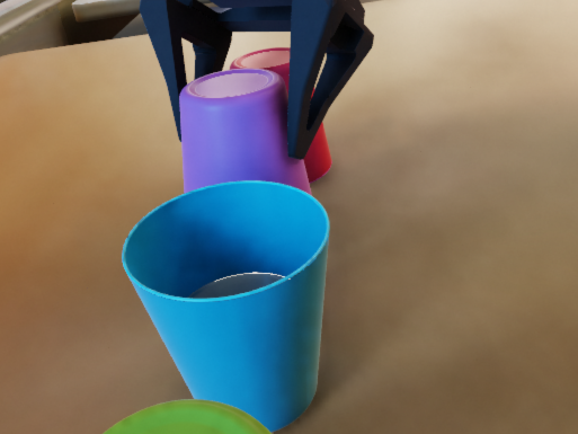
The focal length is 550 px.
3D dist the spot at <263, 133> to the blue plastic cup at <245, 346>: 12 cm
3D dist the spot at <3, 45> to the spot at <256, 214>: 96 cm
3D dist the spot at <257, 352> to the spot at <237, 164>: 11 cm
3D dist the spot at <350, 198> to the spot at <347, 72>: 11 cm
